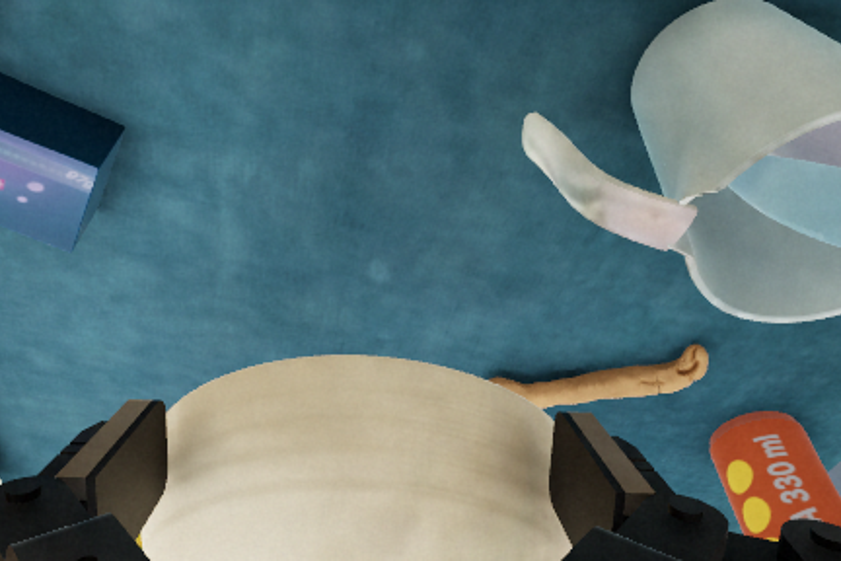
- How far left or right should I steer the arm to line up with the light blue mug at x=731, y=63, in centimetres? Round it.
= 12 to the right
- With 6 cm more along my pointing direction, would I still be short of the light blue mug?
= Yes.
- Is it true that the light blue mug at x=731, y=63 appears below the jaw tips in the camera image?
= No.
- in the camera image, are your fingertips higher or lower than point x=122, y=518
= Higher.
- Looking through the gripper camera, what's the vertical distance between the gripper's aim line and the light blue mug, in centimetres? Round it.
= 9 up
